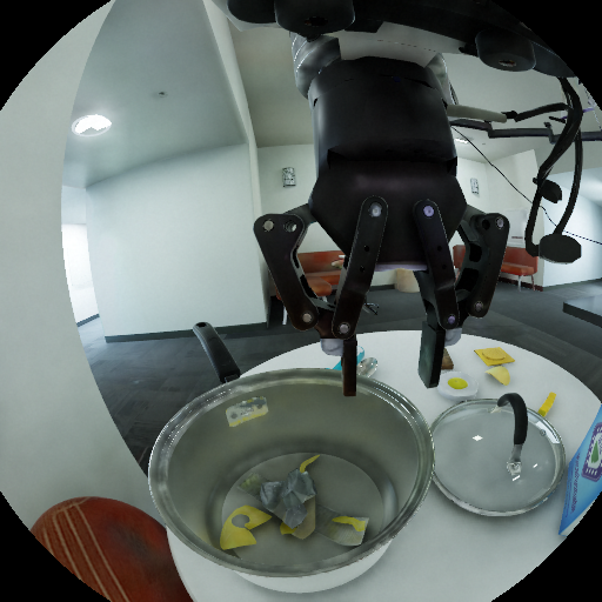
Camera distance of the toy fried egg at column 452, row 387 in centimetres? Round it. Just the number.
28

whats closer to the camera the steel pot at column 285, row 428 or the crumpled silver wrapper at column 272, row 496
crumpled silver wrapper

Give me the range from the camera to point column 274, row 389. (Unit: centimetres) Round it. Just the number.
21

At what distance from the camera does point column 544, row 395 appear in centimetres? Round it. Just the number.
20

